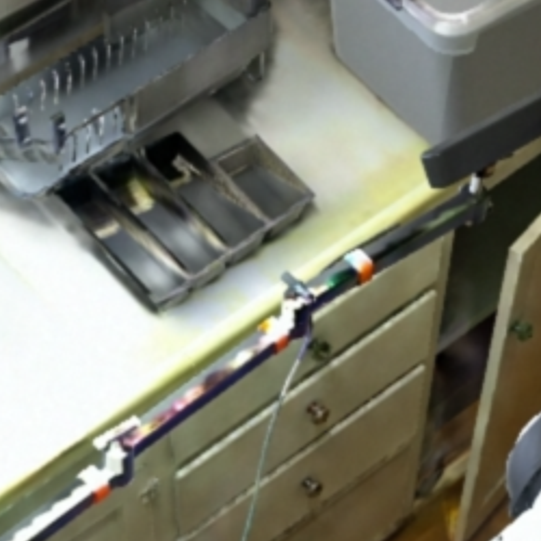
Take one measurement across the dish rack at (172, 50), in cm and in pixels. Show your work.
Physical span: about 19.1 cm
Opposite edges: (63, 6), (136, 140)
Span in pixels = sqrt((136 - 63)^2 + (140 - 6)^2) = 153 px
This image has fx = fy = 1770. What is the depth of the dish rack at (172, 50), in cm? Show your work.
Depth = focal length * physical span / span in pixels = 1770 * 19.1 / 153 = 221.0 cm
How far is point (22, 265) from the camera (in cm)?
215.1
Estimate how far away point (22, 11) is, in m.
2.204
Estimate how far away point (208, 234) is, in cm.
212.3
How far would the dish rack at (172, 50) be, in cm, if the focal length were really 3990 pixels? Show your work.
Depth = focal length * physical span / span in pixels = 3990 * 19.1 / 153 = 498.1 cm
